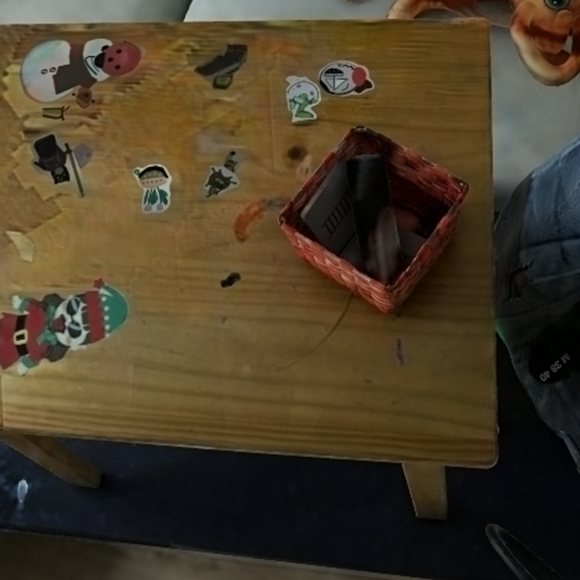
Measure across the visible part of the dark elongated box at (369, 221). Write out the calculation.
True size ~ 3.8 cm
Edges: (354, 224), (394, 217)
Apparent size = sqrt((394 - 354)**2 + (224 - 217)**2) = 41 px
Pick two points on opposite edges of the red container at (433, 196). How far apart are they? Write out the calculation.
True size ~ 14.0 cm
Edges: (331, 277), (414, 151)
Apparent size = sqrt((414 - 331)**2 + (277 - 151)**2) = 151 px
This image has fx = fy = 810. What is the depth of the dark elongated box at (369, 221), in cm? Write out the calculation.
Distance from the camera = focal length * true size / apparent size = 810 * 3.8 / 41 = 75.1 cm
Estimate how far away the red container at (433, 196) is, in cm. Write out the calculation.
Distance from the camera = focal length * true size / apparent size = 810 * 14.0 / 151 = 75.1 cm
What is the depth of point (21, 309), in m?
0.822
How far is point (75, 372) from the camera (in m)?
0.783
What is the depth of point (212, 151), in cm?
88.0
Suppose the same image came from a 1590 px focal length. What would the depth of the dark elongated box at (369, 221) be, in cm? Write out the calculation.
Distance from the camera = focal length * true size / apparent size = 1590 * 3.8 / 41 = 147.4 cm
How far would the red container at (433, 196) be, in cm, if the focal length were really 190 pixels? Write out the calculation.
Distance from the camera = focal length * true size / apparent size = 190 * 14.0 / 151 = 17.6 cm
